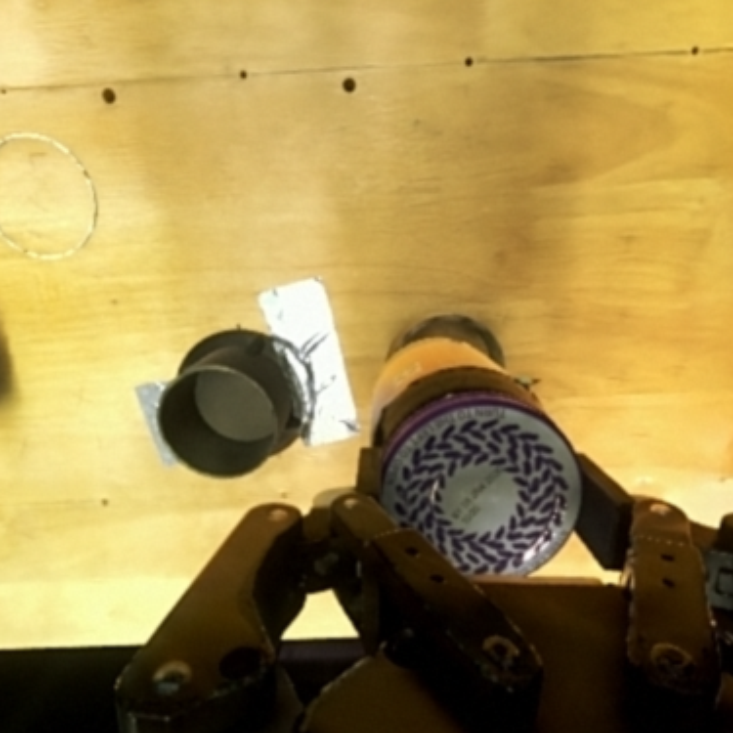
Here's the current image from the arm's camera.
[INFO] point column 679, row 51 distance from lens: 32.1 cm
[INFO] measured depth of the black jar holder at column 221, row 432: 37.3 cm
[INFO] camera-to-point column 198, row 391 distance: 36.6 cm
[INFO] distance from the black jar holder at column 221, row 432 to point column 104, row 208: 18.0 cm
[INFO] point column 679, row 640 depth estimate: 6.7 cm
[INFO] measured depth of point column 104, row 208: 34.7 cm
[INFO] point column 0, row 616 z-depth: 41.5 cm
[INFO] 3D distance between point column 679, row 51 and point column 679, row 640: 38.1 cm
